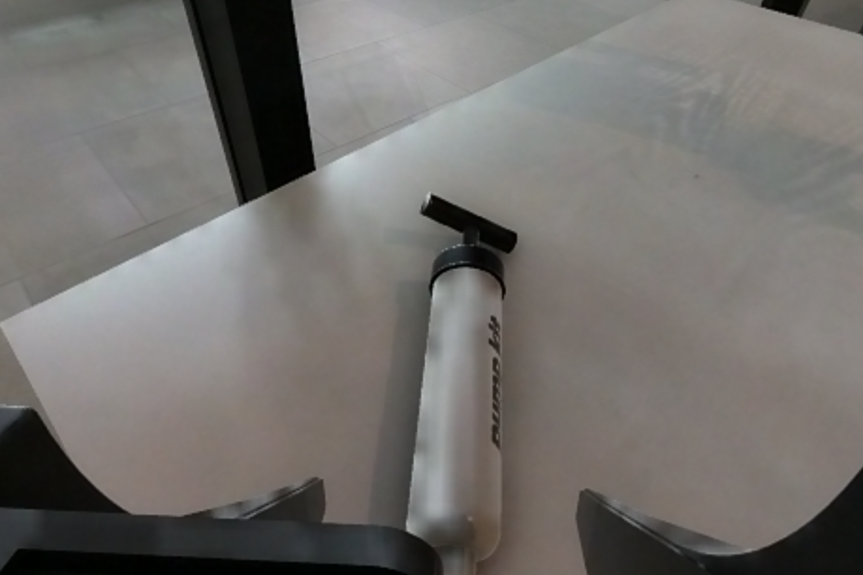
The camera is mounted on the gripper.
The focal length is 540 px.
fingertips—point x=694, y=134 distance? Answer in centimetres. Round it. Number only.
38
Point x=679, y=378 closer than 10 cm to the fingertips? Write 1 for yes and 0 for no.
0
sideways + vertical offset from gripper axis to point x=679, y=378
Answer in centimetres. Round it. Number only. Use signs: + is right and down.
11, 5
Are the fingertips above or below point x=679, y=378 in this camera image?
below
